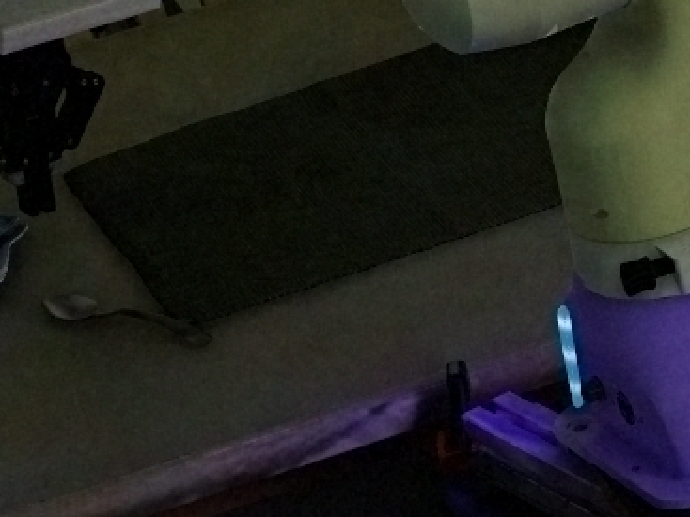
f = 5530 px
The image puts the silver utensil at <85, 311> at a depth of three hundred ninety-seven centimetres.
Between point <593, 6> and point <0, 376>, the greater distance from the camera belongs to point <0, 376>.
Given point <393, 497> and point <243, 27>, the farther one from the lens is point <243, 27>.
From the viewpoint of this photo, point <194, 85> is four hundred thirty centimetres away.
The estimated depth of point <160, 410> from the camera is three hundred eighty-one centimetres.
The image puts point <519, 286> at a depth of three hundred eighty-six centimetres.
